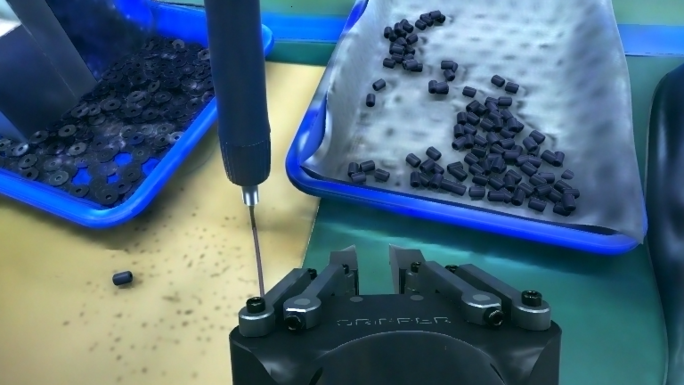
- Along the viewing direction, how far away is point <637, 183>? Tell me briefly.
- Approximately 28.4 centimetres.
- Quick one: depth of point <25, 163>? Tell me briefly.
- That's 34.8 centimetres.
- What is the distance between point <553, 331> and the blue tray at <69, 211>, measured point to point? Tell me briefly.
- Around 29.9 centimetres.
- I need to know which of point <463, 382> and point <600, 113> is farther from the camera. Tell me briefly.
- That's point <600, 113>.
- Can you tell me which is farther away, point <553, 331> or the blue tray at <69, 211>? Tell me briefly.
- The blue tray at <69, 211>.
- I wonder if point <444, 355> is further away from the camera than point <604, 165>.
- No
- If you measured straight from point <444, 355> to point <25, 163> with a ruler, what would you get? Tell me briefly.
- Just about 39.1 centimetres.
